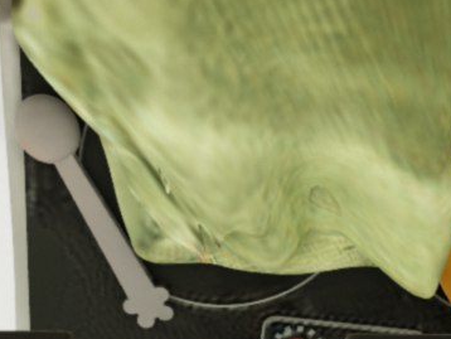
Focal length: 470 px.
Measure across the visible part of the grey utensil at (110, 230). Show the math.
Real size ~ 10.3 cm
Edge pixels: (27, 98), (166, 319)
Size in pixels = sqrt((166 - 27)**2 + (319 - 98)**2) = 261 px
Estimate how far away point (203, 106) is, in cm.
15.1
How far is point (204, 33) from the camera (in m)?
0.15
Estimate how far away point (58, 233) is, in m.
0.19
